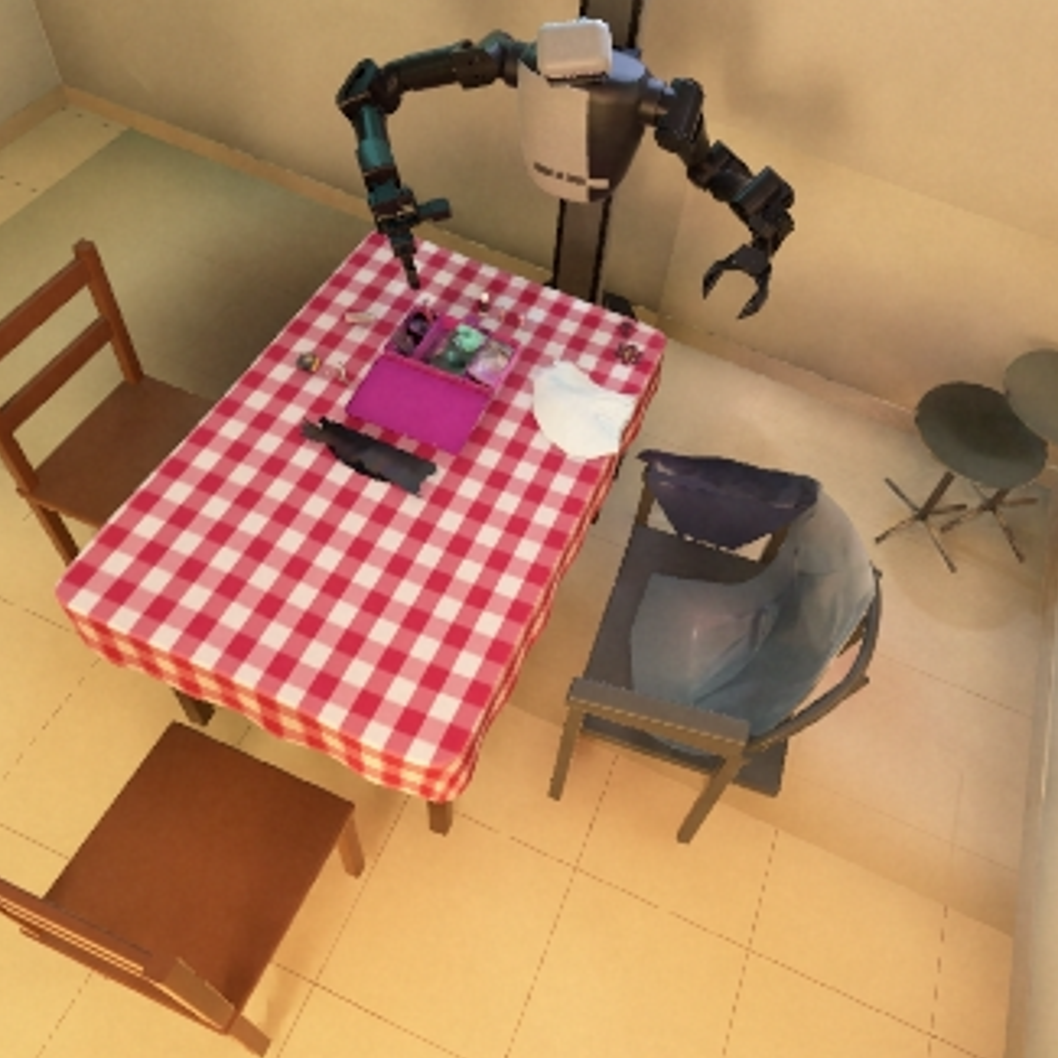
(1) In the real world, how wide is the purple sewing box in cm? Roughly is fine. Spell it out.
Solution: twenty-eight centimetres
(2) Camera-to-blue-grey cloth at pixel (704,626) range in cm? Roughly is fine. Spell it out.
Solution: two hundred twenty-eight centimetres
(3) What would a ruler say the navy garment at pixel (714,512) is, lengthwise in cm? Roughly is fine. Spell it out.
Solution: thirty-five centimetres
